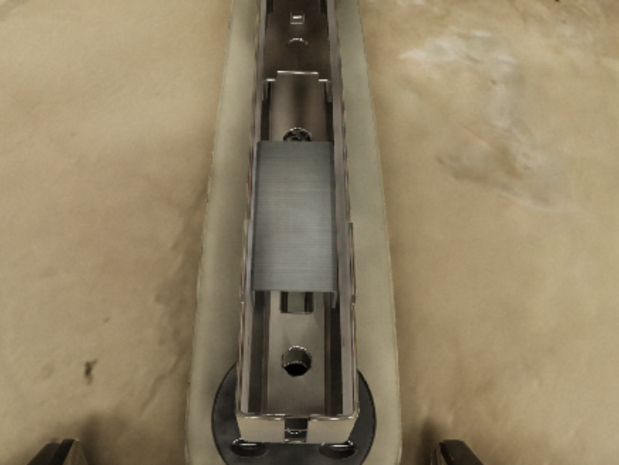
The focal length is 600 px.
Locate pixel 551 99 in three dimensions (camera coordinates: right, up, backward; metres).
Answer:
(0.062, 0.035, -0.145)

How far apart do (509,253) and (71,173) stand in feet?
0.320

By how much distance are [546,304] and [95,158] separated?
0.339 feet

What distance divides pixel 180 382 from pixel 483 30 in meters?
0.121

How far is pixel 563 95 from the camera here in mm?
147

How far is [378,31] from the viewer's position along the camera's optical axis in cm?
15.3

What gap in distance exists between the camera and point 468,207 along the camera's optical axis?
12.8 cm

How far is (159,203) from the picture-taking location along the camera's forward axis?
12.6 cm

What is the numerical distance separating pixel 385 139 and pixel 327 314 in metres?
0.061

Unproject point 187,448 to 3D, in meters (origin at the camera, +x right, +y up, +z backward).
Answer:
(-0.020, -0.035, -0.093)

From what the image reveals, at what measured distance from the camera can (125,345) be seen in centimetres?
11.0

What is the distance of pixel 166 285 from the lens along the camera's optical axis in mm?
117

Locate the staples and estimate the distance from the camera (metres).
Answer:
(282, 237), 0.091 metres

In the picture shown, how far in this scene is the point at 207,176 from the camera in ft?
0.424

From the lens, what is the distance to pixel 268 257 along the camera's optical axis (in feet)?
0.293
